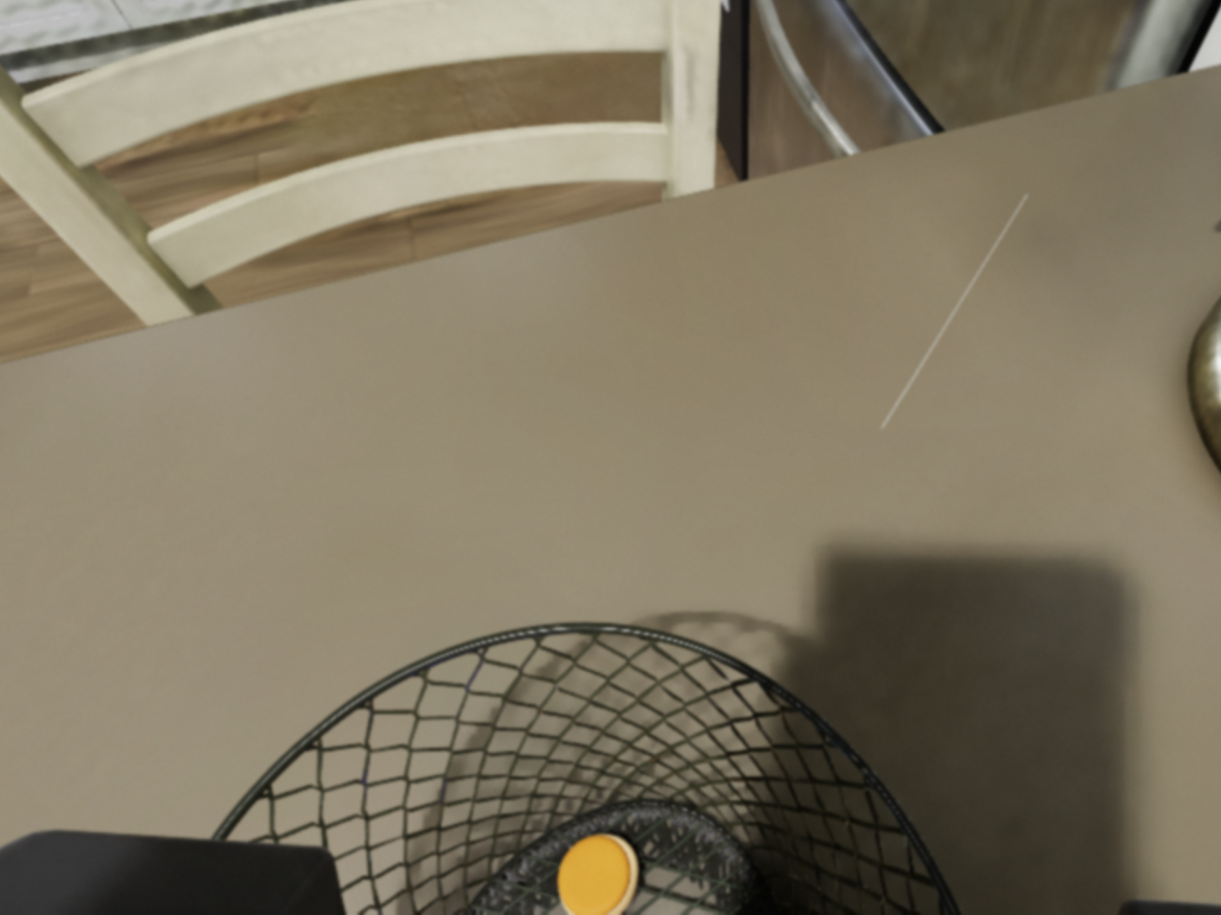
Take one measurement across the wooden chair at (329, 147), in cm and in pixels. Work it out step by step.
Actual size: about 42.5 cm
Endpoints: (25, 200), (717, 80)
Size in the image = sqrt((717 - 25)^2 + (200 - 80)^2) = 702 px
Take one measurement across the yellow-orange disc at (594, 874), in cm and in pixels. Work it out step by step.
Actual size: about 2.5 cm
Endpoints: (558, 874), (638, 874)
Size in the image = 638 - 558 = 80 px
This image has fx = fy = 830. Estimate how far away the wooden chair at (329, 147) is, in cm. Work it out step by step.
Depth = focal length * actual size / size in the image = 830 * 42.5 / 702 = 50.2 cm
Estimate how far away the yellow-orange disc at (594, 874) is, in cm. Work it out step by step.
Depth = focal length * actual size / size in the image = 830 * 2.5 / 80 = 25.9 cm
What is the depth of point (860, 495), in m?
0.34
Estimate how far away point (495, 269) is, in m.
0.41
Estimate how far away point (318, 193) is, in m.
0.58
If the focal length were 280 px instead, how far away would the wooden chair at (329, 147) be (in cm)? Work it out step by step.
Depth = focal length * actual size / size in the image = 280 * 42.5 / 702 = 17.0 cm
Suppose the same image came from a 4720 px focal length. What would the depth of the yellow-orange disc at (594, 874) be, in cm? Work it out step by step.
Depth = focal length * actual size / size in the image = 4720 * 2.5 / 80 = 147.5 cm
